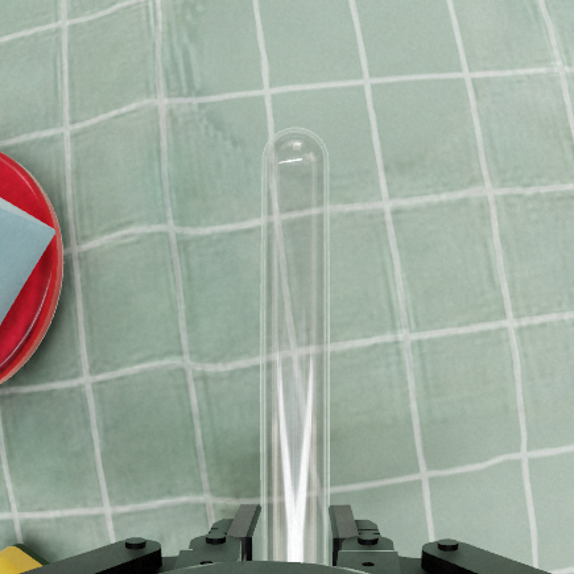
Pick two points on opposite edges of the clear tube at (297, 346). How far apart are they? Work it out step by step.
Actual span ≈ 2.0 cm
Opposite edges: (259, 346), (329, 346)
Span in the image = 329 − 259 = 70 px
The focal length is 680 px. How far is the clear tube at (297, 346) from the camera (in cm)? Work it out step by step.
Depth = focal length × actual span ÷ span in the image = 680 × 2.0 ÷ 70 = 19.4 cm
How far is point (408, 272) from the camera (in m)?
0.234
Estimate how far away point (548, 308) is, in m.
0.234
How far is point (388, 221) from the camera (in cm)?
23.5
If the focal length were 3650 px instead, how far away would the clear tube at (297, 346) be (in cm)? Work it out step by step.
Depth = focal length × actual span ÷ span in the image = 3650 × 2.0 ÷ 70 = 104.3 cm
